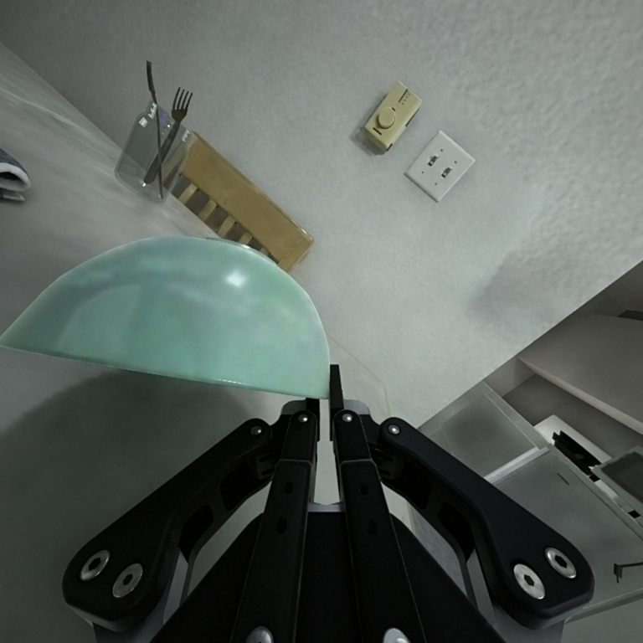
Which is farther from the spot the photo was taken from, the clear glass jar seen at (146, 162) or the surface at (532, 336)? Answer in JSON.
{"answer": "surface at (532, 336)"}
Which has more distance from the camera: the surface at (50, 63) or the surface at (275, 455)? Answer in JSON.
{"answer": "surface at (50, 63)"}
Which is the more faraway one, the mint green bowl seen at (188, 288) or the surface at (483, 337)? Answer in JSON.
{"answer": "surface at (483, 337)"}
